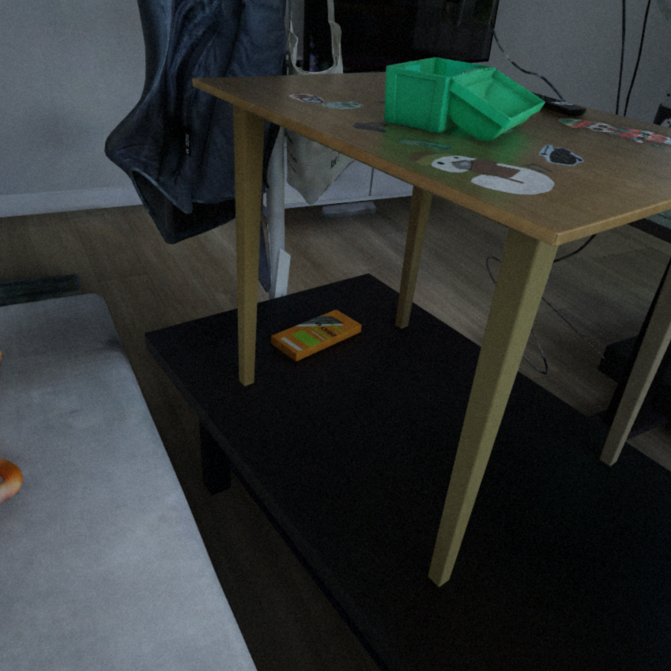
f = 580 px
A straight line from the orange carton seen at [326, 325] to the green storage box seen at [464, 91] would be 69.5 centimeters long.
The orange carton seen at [326, 325] is at a depth of 125.7 centimeters.
Taking depth into account, the surface at [166, 575] and the surface at [469, 571] are 40.1 centimeters apart.
